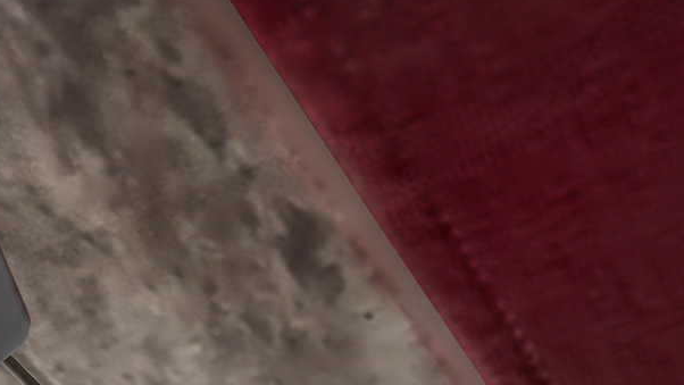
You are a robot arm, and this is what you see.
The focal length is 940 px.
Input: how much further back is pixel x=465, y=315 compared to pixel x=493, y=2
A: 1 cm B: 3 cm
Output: B
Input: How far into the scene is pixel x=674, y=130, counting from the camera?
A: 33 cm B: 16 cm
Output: B
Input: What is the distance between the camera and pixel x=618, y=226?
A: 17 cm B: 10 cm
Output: A
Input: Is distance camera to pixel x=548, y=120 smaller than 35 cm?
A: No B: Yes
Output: B
